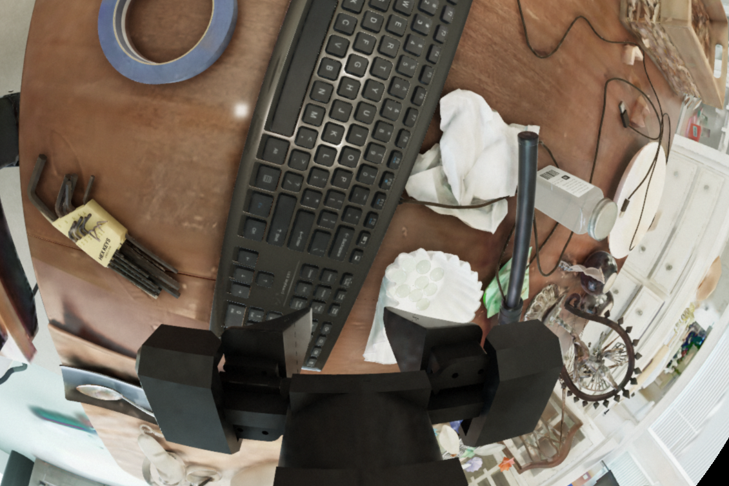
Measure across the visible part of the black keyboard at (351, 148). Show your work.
Physical span ≈ 13.9 cm
Edge pixels: (253, 114), (412, 170)
Apparent span = √((412 − 253)² + (170 − 114)²) = 169 px
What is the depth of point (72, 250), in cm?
25.1
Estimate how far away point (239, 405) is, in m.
0.108
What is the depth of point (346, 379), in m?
0.098
